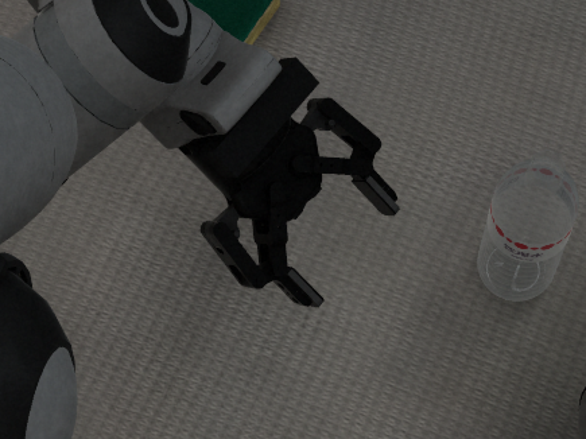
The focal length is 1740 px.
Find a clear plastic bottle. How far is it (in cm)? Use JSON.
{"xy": [522, 225], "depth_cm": 129.4}
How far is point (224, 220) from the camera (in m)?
1.253
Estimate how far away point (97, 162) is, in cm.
151.0
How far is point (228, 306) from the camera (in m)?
1.457
